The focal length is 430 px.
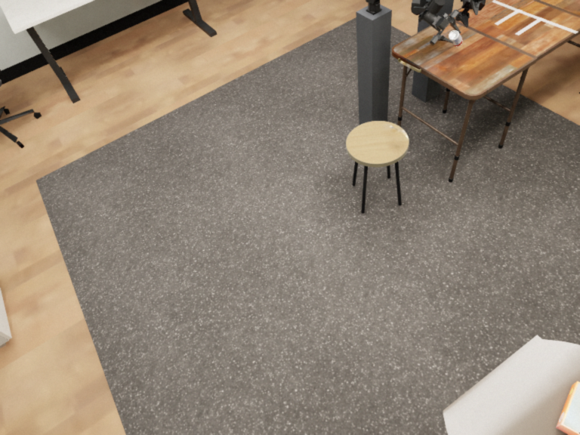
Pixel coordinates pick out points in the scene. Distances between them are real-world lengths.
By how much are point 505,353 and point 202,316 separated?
5.016 feet

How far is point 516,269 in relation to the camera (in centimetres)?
223.5

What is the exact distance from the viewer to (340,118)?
3.147 meters

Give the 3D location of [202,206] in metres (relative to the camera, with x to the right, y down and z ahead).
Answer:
(-0.583, -0.073, 2.830)

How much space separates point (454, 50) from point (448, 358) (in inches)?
62.87

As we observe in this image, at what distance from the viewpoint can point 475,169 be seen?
267.3cm

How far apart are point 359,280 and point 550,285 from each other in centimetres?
95.3

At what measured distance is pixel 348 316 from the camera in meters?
2.215

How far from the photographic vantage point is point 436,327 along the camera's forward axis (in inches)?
83.22

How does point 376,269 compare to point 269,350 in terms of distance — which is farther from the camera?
point 376,269

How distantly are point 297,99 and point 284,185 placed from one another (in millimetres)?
895

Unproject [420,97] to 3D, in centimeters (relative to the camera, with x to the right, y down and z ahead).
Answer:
(95.4, -88.2, 312.4)

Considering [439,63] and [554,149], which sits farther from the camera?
[554,149]

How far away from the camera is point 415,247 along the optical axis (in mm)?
2403

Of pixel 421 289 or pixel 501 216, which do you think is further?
pixel 501 216

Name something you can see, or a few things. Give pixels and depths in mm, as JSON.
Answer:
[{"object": "stool", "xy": [394, 144], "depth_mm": 2281}]

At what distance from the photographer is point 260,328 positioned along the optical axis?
2.248 m

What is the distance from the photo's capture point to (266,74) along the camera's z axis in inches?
142.81
